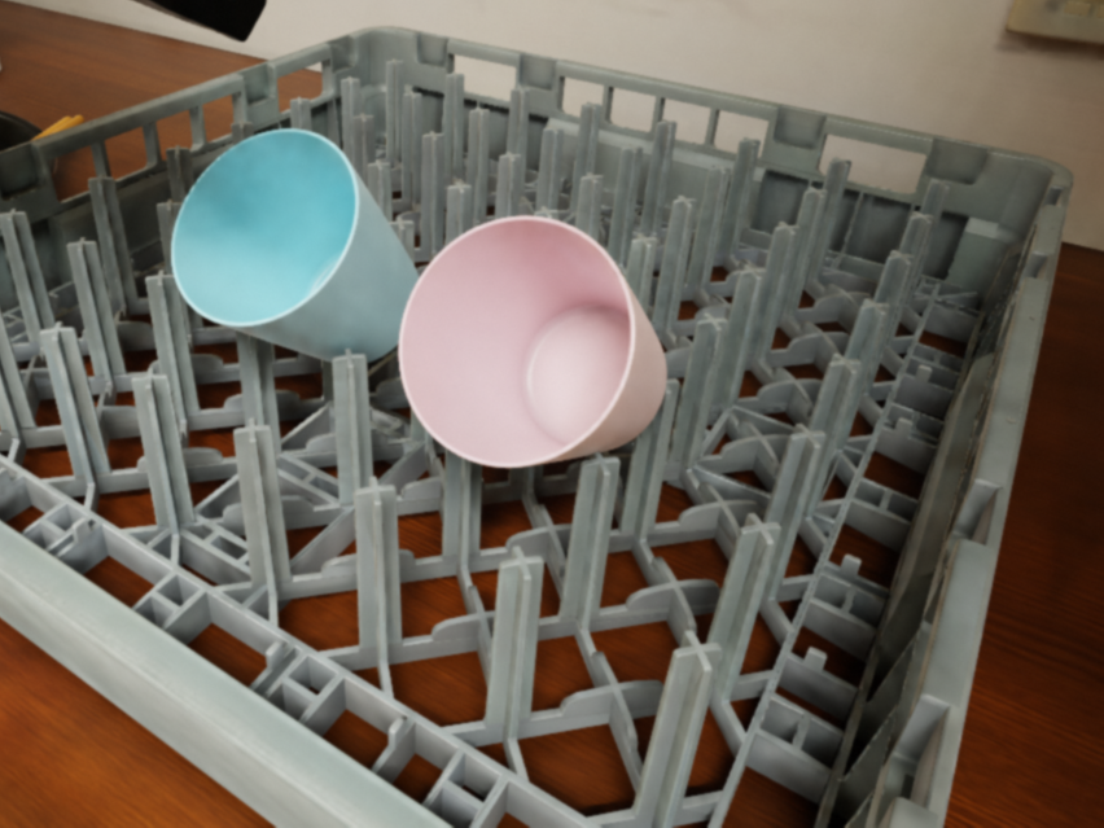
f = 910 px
[request] Judging by the image, how wide do you think the pink cup located at (x=487, y=344) is? Spell it out.
[reply] seventy-eight millimetres
[request] What's the z-distance of the grey dishwasher rack located at (x=389, y=86) from the camera? Spell it out.
[reply] six hundred seventy-four millimetres
[request] Give the depth of the blue cup located at (x=310, y=245) relative to the camera. Spell it out.
[reply] three hundred ninety millimetres
[request] How far is the grey dishwasher rack located at (x=389, y=86) located from the pink cup located at (x=487, y=344)? Spell it out.
[reply] three hundred ninety-six millimetres
